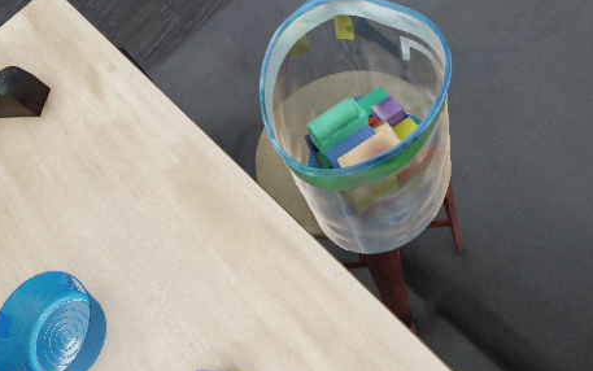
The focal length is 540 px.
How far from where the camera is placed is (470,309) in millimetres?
1450

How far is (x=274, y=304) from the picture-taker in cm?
54.0

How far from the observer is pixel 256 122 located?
74.86 inches

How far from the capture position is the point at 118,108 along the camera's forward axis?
0.72 metres

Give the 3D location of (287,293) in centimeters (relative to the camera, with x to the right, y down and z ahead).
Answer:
(-0.9, 10.7, 54.1)

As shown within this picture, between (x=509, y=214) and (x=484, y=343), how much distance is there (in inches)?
14.10

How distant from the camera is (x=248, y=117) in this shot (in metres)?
1.92

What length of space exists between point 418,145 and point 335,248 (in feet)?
3.22

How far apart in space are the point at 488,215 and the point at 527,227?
0.332ft

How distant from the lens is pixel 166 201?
2.065 ft

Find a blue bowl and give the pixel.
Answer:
(22, 354)

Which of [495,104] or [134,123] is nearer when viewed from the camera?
[134,123]

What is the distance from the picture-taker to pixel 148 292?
0.58m

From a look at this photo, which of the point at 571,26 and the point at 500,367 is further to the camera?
the point at 571,26

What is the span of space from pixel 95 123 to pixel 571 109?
1.41 m

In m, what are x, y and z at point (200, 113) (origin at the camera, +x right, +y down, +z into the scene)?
(-0.357, -0.267, 1.988)

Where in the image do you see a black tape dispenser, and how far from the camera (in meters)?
(8, 97), 0.713 meters

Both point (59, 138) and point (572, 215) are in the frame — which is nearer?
point (59, 138)

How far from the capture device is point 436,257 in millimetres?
1532
